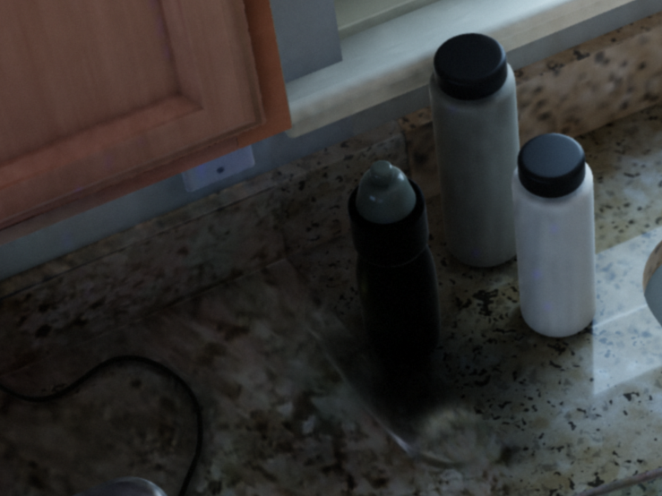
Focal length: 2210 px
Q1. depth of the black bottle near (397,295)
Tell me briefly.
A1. 193cm.

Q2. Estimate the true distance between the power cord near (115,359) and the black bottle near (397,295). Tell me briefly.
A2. That's roughly 29cm.

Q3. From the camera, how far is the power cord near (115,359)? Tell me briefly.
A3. It's roughly 205cm from the lens.

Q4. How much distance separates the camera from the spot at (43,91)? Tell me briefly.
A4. Approximately 144cm.

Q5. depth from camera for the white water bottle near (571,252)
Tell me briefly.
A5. About 193cm.

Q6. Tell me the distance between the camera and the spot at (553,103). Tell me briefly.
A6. I'd say 212cm.

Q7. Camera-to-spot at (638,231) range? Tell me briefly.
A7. I'd estimate 209cm.

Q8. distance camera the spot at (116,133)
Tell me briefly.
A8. That's 149cm.

